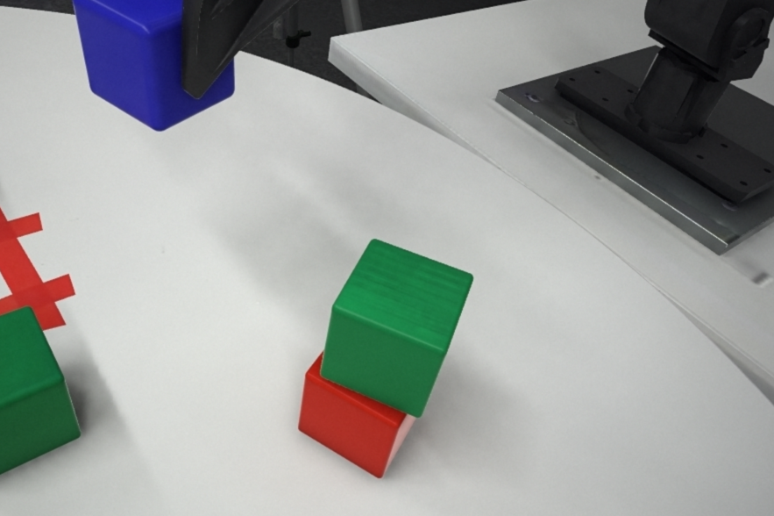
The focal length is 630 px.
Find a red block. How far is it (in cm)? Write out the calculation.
Pixel: (353, 434)
Edge pixels: (303, 385), (400, 444)
Size in the image = sqrt((400 - 303)^2 + (444 - 385)^2) = 114 px
True size: about 5.5 cm
Distance = focal length * true size / size in the image = 630 * 5.5 / 114 = 30.4 cm
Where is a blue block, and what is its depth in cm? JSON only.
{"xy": [120, 50], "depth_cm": 25.6}
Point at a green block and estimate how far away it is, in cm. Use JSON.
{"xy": [400, 331], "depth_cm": 25.0}
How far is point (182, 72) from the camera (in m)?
0.26
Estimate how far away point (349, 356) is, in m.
0.27
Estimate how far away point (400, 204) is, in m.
0.47
